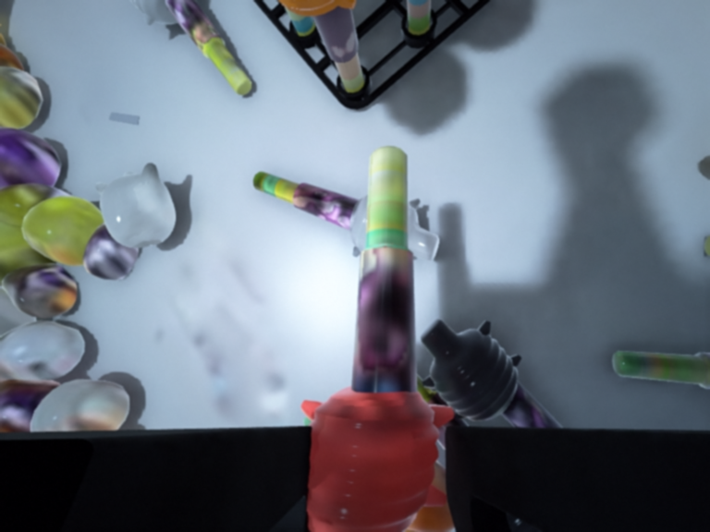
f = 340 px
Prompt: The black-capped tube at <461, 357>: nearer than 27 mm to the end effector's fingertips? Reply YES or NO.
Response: NO

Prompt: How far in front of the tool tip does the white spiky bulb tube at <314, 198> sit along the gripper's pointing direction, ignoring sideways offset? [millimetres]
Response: Approximately 61 mm

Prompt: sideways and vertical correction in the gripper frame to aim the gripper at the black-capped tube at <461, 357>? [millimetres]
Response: 29 mm right, then 13 mm up

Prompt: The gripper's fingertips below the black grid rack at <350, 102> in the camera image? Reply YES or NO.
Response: YES

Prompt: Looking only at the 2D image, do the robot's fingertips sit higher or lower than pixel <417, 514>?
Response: Higher

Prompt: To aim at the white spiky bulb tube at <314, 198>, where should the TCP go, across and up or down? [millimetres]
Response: 21 mm left, then 71 mm up

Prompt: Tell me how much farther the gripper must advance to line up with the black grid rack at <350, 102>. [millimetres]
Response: Approximately 70 mm

